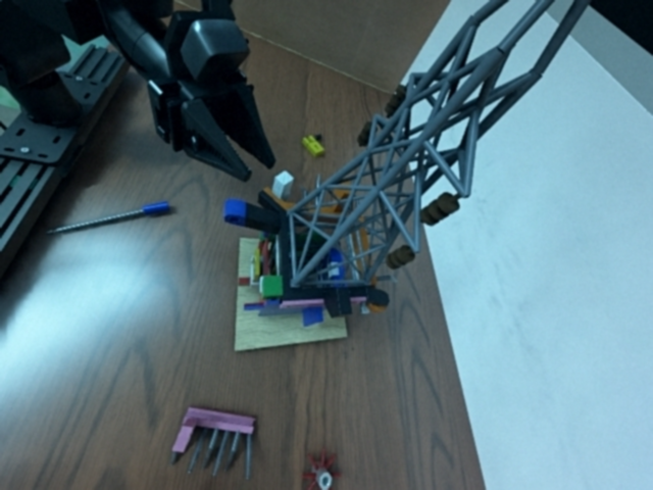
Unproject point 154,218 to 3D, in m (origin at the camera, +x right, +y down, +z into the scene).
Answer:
(-0.302, -0.046, 0.381)

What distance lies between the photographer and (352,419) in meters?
0.361

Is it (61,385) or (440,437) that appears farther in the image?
(440,437)

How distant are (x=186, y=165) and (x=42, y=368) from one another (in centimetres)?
36.4

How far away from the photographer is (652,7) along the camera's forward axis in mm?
388

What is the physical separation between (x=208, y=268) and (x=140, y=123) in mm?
349

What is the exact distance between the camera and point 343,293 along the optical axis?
0.193 meters

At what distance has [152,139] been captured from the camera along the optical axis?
44.2 cm

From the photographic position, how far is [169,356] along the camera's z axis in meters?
0.313

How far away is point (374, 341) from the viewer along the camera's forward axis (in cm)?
43.0

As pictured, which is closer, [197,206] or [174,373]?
[174,373]

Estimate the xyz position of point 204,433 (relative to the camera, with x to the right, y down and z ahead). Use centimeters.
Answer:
(-15.8, 24.4, 28.2)

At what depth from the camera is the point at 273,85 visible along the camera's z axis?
2.136ft

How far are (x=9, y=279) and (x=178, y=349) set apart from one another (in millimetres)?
231

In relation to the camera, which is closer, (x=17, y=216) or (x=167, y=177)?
(x=17, y=216)

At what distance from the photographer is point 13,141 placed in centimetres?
31.6

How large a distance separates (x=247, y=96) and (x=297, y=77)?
0.612 meters
